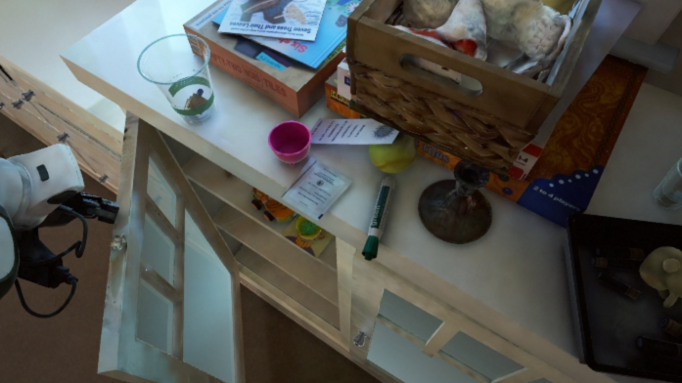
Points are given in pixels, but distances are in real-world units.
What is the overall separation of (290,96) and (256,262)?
104.5 centimetres

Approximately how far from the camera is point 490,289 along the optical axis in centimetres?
49.5

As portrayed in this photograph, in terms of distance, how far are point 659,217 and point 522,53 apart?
1.007ft

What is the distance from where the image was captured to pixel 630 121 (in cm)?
61.9

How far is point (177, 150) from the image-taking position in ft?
3.329

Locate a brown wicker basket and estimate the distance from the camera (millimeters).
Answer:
[387,80], 410 millimeters

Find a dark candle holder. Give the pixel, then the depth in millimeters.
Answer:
[443, 216], 528 millimeters

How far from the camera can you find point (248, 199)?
1.006 metres

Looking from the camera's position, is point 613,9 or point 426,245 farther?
point 613,9

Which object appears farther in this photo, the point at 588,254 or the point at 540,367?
the point at 540,367

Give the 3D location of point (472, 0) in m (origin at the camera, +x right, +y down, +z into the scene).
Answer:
(0.126, -0.184, 0.403)

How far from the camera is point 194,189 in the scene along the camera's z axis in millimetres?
1147

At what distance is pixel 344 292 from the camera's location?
902 mm

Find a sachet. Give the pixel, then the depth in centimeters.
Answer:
[316,178], 57.3 centimeters

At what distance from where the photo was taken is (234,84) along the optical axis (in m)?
0.671

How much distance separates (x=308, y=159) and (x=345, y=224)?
114 mm

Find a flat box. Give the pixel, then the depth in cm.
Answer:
(252, 61), 61.8 cm

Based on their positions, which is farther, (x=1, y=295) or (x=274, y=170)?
(x=274, y=170)

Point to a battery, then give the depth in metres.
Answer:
(610,280), 0.484 metres

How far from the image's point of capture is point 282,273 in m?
1.517

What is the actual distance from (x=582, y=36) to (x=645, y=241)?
0.276m

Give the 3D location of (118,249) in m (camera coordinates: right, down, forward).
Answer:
(-0.344, 0.090, 0.641)
